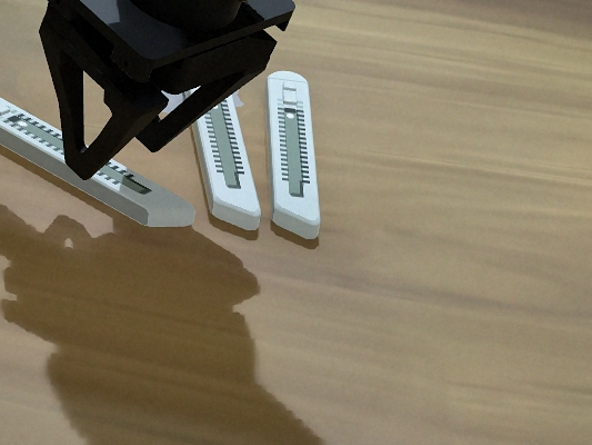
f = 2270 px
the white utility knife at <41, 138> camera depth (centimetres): 109.8
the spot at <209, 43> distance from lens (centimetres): 99.7
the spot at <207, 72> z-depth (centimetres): 101.5
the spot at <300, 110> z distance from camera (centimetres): 116.4
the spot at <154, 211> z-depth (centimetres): 105.7
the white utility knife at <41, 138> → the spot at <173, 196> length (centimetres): 7.6
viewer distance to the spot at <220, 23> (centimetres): 100.2
